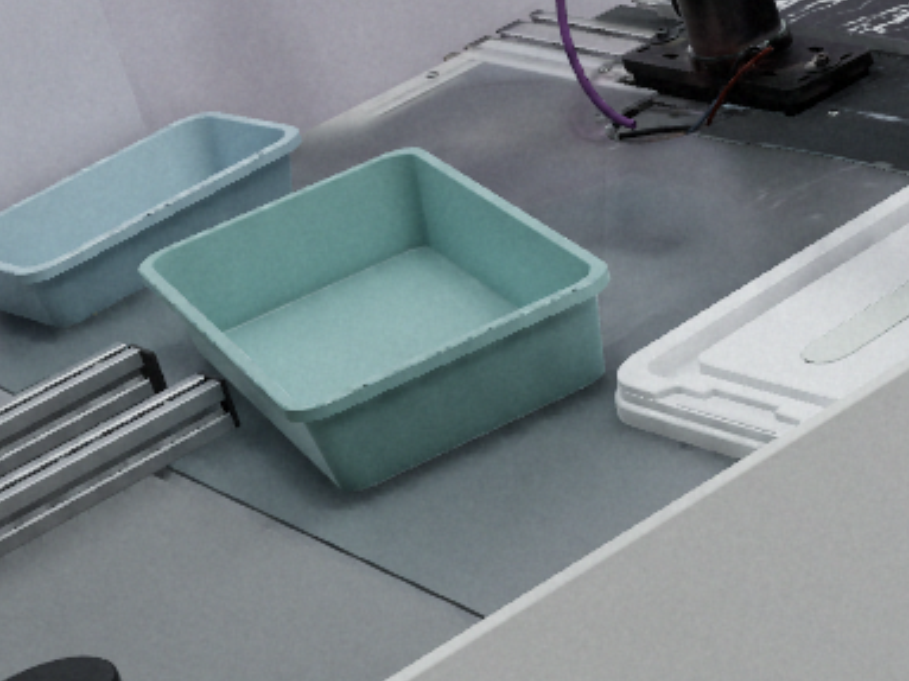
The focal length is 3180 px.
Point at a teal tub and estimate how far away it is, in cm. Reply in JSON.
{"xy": [380, 309], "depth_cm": 189.8}
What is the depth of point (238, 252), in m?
1.94
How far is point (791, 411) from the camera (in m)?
1.56
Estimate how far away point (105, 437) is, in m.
1.75
